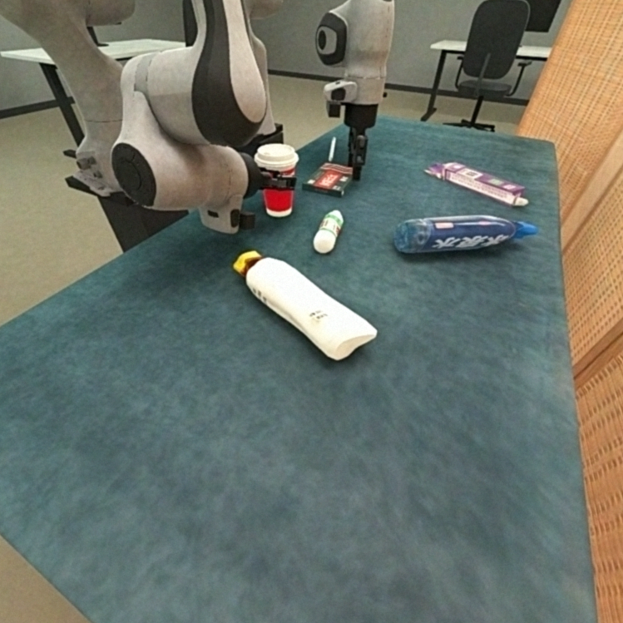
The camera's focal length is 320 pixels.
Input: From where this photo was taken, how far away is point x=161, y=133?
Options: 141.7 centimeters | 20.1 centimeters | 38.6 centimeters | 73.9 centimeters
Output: 38.6 centimeters
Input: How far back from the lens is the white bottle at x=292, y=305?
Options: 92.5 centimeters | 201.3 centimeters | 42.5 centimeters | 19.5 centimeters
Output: 42.5 centimeters
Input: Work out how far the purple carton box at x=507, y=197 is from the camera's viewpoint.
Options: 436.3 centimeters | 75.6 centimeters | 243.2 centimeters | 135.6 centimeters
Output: 75.6 centimeters
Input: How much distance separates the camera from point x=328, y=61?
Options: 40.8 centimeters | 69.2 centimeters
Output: 69.2 centimeters
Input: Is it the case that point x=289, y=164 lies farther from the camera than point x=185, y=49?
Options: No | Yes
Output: Yes
